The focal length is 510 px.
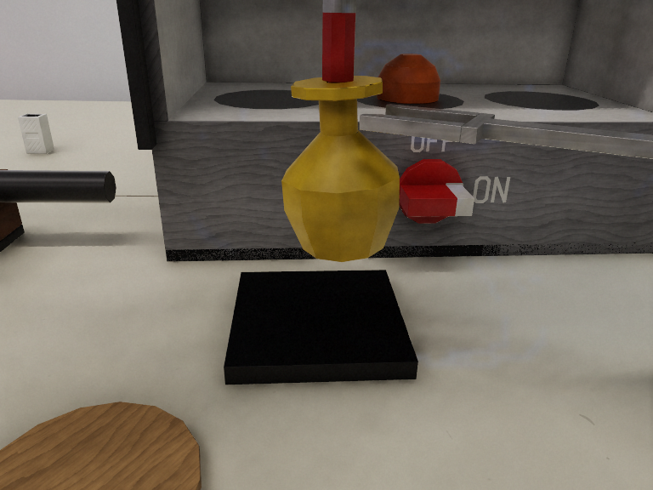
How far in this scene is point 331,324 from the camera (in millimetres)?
221

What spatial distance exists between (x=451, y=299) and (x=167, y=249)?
6.23 inches

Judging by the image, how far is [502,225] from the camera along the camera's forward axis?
29.5 centimetres

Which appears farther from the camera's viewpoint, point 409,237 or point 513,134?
point 409,237

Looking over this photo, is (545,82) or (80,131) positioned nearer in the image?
(545,82)

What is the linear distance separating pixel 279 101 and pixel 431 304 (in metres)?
0.154

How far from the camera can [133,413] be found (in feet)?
0.586

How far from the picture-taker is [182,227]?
0.282m

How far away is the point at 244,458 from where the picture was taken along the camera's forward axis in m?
0.167

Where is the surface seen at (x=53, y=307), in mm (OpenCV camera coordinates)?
(-133, 30, 247)

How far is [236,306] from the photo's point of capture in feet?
0.764

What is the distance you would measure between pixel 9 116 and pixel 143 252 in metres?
0.466

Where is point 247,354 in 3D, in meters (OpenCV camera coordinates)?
(-0.031, 0.043, 0.202)

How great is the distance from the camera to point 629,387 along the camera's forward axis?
202 mm

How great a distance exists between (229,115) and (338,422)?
6.73 inches

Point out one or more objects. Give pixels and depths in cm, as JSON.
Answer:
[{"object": "white coupler", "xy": [43, 144], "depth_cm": 47.8}, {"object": "orange faceted dome", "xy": [401, 82], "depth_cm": 30.7}, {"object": "yellow vase", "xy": [332, 196], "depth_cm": 17.6}, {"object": "fork", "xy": [611, 142], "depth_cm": 14.4}]

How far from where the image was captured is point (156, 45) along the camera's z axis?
24.1 centimetres

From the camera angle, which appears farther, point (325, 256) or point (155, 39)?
point (155, 39)
